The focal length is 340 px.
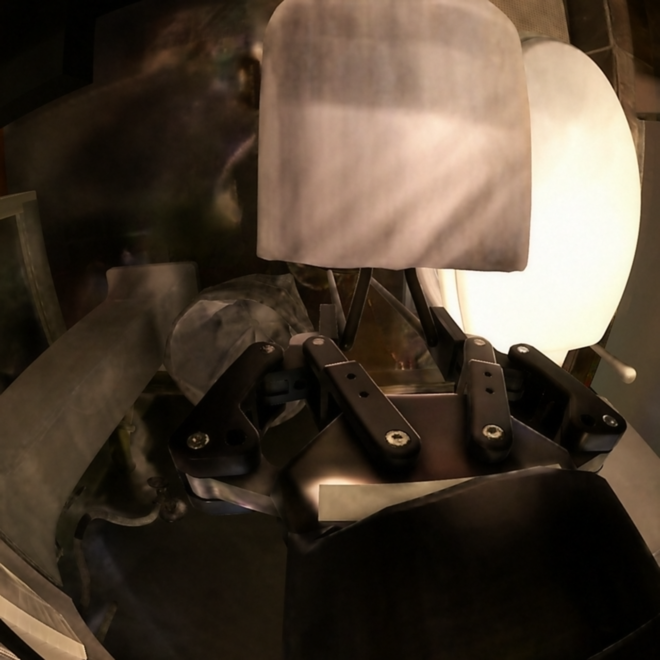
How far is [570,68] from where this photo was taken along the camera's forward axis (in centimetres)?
25.3

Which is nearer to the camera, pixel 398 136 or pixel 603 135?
pixel 398 136

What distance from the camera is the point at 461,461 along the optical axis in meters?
0.075

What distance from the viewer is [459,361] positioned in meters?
0.133

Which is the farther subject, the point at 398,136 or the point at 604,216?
the point at 604,216

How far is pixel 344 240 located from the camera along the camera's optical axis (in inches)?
3.91

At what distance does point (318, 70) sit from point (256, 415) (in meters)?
0.115

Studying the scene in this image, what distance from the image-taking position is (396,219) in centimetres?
9.4

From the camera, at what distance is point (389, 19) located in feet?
0.244

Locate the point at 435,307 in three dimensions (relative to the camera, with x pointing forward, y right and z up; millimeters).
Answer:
(163, 52, 11)

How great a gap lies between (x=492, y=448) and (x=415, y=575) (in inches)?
1.88

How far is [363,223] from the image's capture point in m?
0.096

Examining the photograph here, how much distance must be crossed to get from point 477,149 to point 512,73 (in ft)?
0.148

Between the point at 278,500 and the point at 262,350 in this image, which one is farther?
the point at 262,350

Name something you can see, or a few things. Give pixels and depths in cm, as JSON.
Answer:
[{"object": "white rounded block", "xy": [404, 121], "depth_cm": 8.5}]

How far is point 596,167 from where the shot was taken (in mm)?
306

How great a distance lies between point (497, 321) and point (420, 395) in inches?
13.81

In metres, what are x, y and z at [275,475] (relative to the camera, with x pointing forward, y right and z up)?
(0.079, -0.014, -0.036)
